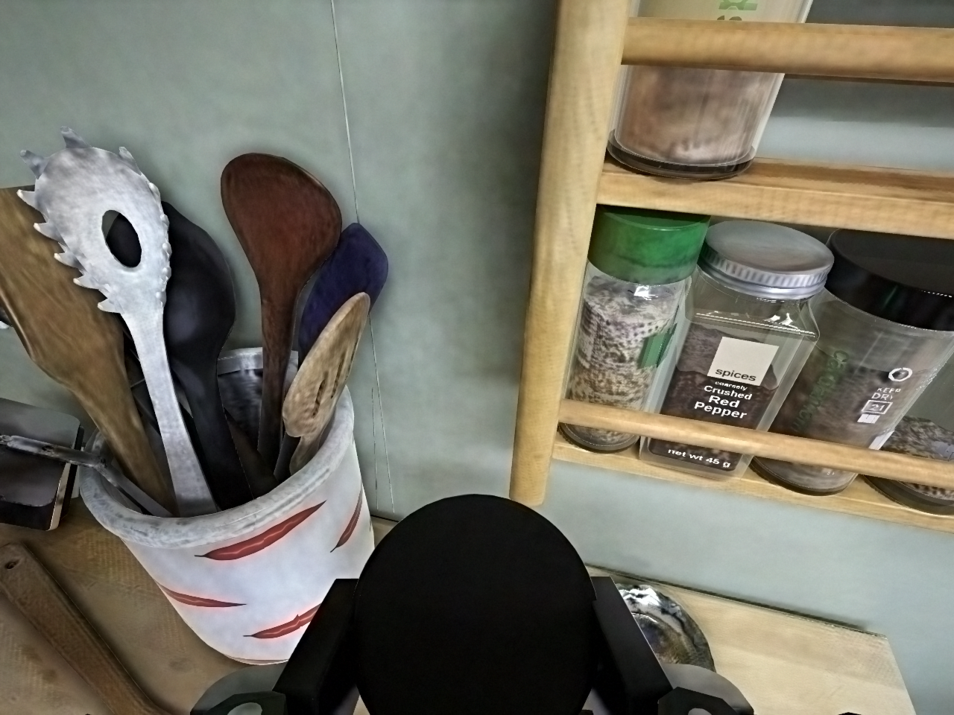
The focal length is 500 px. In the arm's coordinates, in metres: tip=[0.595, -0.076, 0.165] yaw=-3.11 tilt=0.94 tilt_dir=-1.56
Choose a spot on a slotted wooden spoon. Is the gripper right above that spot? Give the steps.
Slotted wooden spoon: pixel (325, 369)
Where the gripper would land: (470, 710)
Gap right in the image ~ -0.061 m
Gap up in the image ~ 0.103 m
Image right, in the arm's axes = (cos(yaw), sin(yaw)) = (cos(-3.11), sin(-3.11)) = (-1.000, -0.032)
Image up, in the arm's axes = (-sin(yaw), cos(yaw)) = (0.032, -1.000)
Move = gap right * image right + gap up * image up = -0.061 * (-1.000, -0.032) + 0.103 * (0.032, -1.000) = (0.064, -0.101) m
New position = tip + move = (0.595, -0.076) + (0.064, -0.101) = (0.659, -0.177) m
Distance to move = sqrt(0.064**2 + (-0.101)**2) = 0.120 m
Lined up (within 0.02 m)? 0.120 >= 0.02, so no
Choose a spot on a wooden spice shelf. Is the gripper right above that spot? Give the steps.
Wooden spice shelf: pixel (577, 107)
Where the gripper would land: (470, 710)
Gap right in the image ~ 0.023 m
Gap up in the image ~ 0.079 m
Image right, in the arm's axes = (cos(yaw), sin(yaw)) = (cos(-3.11), sin(-3.11)) = (-1.000, -0.032)
Image up, in the arm's axes = (-sin(yaw), cos(yaw)) = (0.032, -1.000)
Move = gap right * image right + gap up * image up = 0.023 * (-1.000, -0.032) + 0.079 * (0.032, -1.000) = (-0.020, -0.080) m
New position = tip + move = (0.595, -0.076) + (-0.020, -0.080) = (0.575, -0.156) m
Distance to move = sqrt((-0.020)**2 + (-0.080)**2) = 0.082 m
Lined up (within 0.02 m)? 0.082 >= 0.02, so no
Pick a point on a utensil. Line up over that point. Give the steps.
Utensil: pixel (90, 172)
Where the gripper would land: (470, 710)
Gap right in the image ~ -0.195 m
Gap up in the image ~ 0.202 m
Image right, in the arm's axes = (cos(yaw), sin(yaw)) = (cos(-3.11), sin(-3.11)) = (-1.000, -0.032)
Image up, in the arm's axes = (-sin(yaw), cos(yaw)) = (0.032, -1.000)
Move = gap right * image right + gap up * image up = -0.195 * (-1.000, -0.032) + 0.202 * (0.032, -1.000) = (0.201, -0.196) m
New position = tip + move = (0.595, -0.076) + (0.201, -0.196) = (0.796, -0.272) m
Distance to move = sqrt(0.201**2 + (-0.196)**2) = 0.281 m
Lined up before the move (within 0.02 m)? 0.281 >= 0.02, so no
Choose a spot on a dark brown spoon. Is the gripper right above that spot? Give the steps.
Dark brown spoon: pixel (278, 229)
Where the gripper would land: (470, 710)
Gap right in the image ~ -0.110 m
Gap up in the image ~ 0.210 m
Image right, in the arm's axes = (cos(yaw), sin(yaw)) = (cos(-3.11), sin(-3.11)) = (-1.000, -0.032)
Image up, in the arm's axes = (-sin(yaw), cos(yaw)) = (0.032, -1.000)
Move = gap right * image right + gap up * image up = -0.110 * (-1.000, -0.032) + 0.210 * (0.032, -1.000) = (0.117, -0.206) m
New position = tip + move = (0.595, -0.076) + (0.117, -0.206) = (0.712, -0.282) m
Distance to move = sqrt(0.117**2 + (-0.206)**2) = 0.237 m
Lined up (within 0.02 m)? 0.237 >= 0.02, so no
